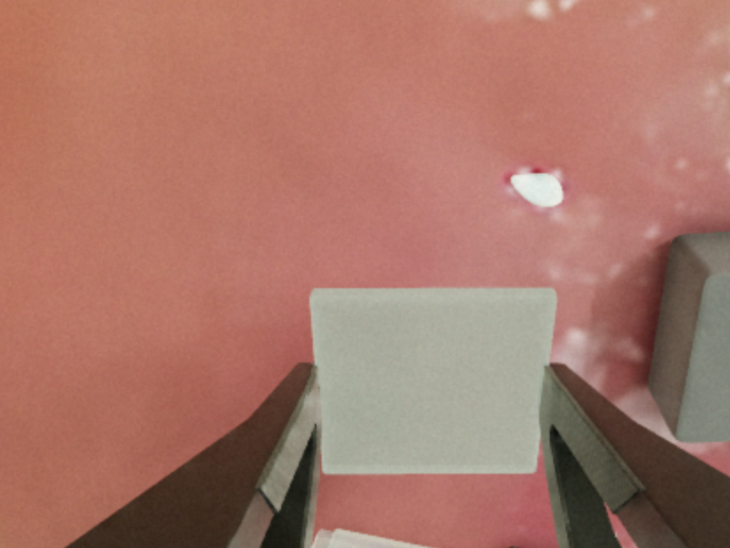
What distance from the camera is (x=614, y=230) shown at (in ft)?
0.599

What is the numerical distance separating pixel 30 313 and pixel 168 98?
77 millimetres

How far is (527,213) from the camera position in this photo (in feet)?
0.595

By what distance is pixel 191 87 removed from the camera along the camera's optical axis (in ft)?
0.556

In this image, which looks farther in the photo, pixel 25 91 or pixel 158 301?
pixel 158 301

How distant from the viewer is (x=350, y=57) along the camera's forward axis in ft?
0.539

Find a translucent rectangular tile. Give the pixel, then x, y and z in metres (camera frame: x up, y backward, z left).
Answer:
[432, 407], at (-0.030, -0.163, -0.016)

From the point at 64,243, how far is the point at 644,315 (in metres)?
0.160

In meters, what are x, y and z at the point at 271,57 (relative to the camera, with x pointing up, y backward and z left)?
(0.052, -0.165, 0.022)

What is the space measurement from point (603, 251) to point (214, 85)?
0.109m

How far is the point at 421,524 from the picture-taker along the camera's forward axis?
0.775 ft

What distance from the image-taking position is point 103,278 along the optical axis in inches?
7.73

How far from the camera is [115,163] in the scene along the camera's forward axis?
180mm

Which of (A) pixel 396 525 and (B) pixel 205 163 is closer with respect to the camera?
(B) pixel 205 163

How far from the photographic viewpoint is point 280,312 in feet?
0.653

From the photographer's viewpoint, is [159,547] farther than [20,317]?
No

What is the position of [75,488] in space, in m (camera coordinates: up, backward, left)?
(-0.068, -0.234, 0.093)
